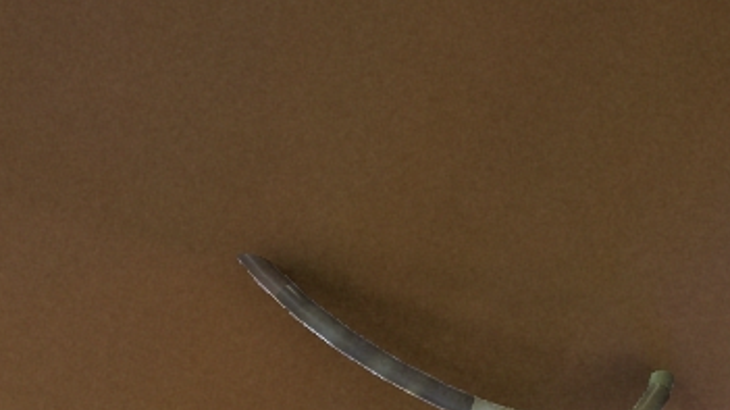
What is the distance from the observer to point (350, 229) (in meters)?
0.297

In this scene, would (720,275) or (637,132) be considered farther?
(720,275)

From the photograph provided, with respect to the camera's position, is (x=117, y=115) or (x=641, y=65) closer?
(x=641, y=65)

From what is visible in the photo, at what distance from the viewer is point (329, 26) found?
260 mm

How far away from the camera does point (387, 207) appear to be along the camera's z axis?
0.290m

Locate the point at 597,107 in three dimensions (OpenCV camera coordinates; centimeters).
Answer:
(3.2, -1.4, 26.4)

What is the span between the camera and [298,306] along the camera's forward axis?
304 mm

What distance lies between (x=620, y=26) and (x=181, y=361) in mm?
121

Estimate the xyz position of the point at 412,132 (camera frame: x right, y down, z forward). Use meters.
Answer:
(0.007, -0.011, 0.275)

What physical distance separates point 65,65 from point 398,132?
50 mm

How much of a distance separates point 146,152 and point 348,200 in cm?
3.2

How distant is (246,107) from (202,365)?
0.075 metres

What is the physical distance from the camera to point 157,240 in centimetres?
30.9

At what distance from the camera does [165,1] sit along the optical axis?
0.262 meters

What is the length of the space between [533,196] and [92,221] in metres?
0.075

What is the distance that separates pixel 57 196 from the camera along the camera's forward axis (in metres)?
0.304

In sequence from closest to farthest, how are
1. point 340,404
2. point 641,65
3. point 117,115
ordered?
1. point 641,65
2. point 117,115
3. point 340,404

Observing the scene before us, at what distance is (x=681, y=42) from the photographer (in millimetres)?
251

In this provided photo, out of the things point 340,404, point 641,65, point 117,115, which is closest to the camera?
point 641,65

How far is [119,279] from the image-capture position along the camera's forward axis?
0.320 m

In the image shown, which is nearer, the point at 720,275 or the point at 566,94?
the point at 566,94

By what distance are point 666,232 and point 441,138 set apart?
3.7cm

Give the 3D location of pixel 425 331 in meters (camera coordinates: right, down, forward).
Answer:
(0.010, 0.021, 0.316)
